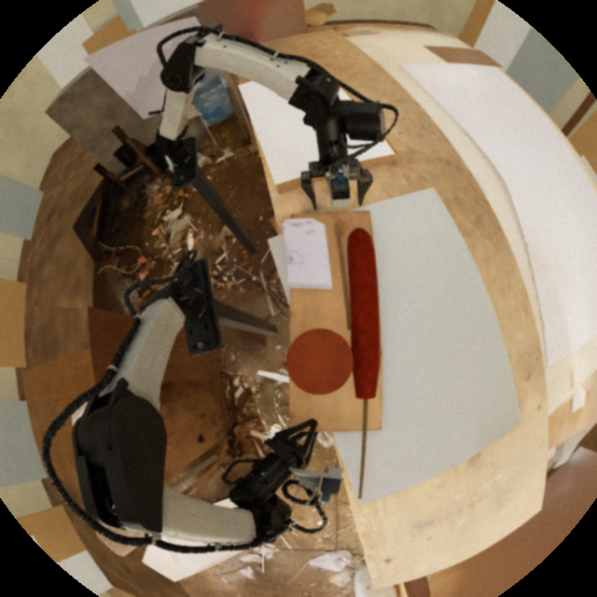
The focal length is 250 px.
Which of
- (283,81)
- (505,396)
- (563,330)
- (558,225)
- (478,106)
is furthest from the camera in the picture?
(478,106)

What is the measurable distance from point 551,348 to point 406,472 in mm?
607

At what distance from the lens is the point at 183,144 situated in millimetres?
547

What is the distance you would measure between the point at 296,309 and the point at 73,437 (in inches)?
16.29

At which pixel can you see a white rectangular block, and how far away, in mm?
(303, 270), 456 mm

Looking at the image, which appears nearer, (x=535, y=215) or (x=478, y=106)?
(x=535, y=215)

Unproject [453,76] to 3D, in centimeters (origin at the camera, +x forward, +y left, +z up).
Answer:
(72.9, -81.1, 115.6)

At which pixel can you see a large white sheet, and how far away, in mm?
(554, 213), 532 mm

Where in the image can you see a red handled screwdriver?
(362,284)

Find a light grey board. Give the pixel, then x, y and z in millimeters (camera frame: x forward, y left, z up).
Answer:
[470,403], at (398, -360, -220)

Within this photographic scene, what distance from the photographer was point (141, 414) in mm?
175

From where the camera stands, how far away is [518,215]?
0.548 meters

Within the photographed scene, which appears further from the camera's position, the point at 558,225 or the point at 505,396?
the point at 558,225

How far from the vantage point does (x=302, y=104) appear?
0.307 metres

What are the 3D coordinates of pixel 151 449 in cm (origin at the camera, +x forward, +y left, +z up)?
(16.3, 13.0, -13.3)

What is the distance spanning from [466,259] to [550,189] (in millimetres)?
738

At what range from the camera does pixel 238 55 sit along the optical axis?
235mm

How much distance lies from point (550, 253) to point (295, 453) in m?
0.973

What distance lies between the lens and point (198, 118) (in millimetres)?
1243

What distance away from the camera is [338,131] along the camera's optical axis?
14.26 inches

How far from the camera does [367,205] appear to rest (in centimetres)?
51.1
